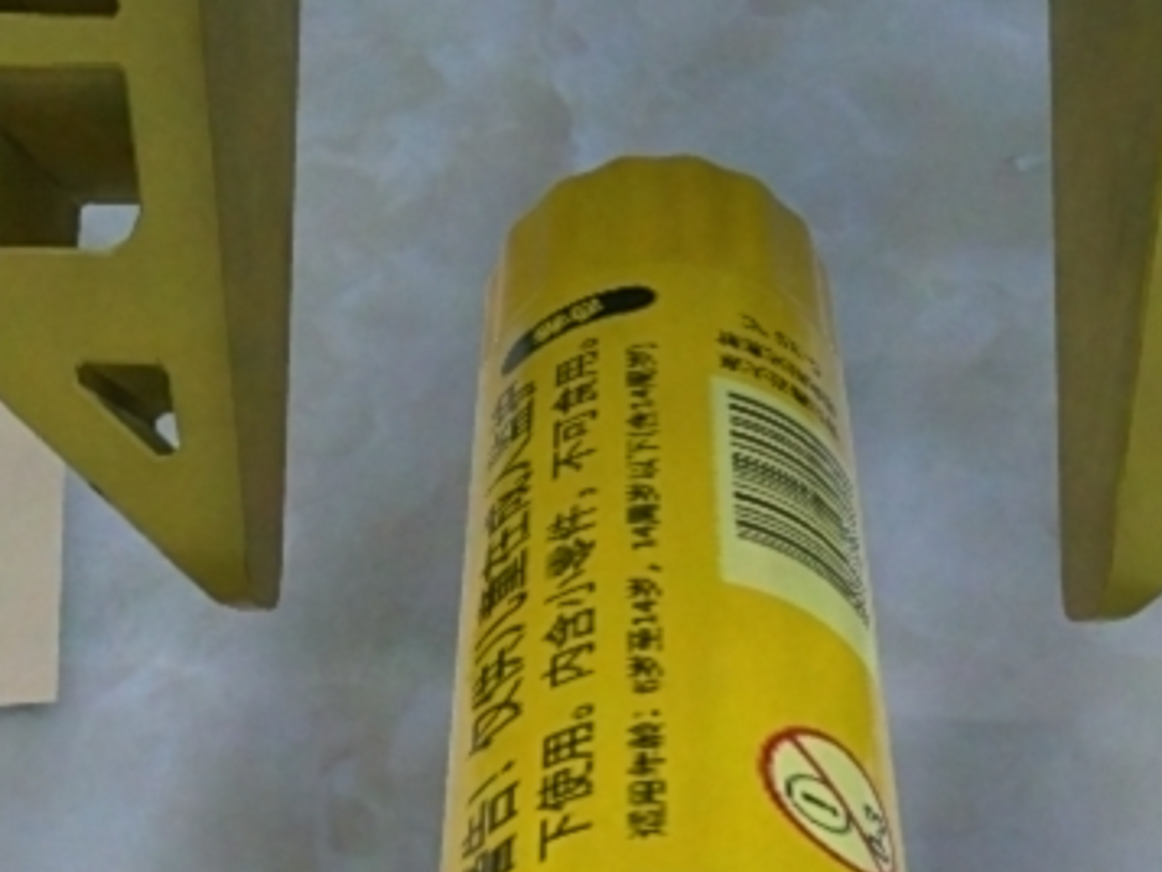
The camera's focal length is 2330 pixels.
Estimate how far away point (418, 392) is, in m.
0.350
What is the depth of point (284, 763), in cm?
31.0
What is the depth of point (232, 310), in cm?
13.8
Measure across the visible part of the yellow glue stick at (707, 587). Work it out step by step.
True size ~ 2.4 cm
Edge pixels: (462, 592), (868, 584)
Size in the image = sqrt((868 - 462)**2 + (592 - 584)**2) = 406 px
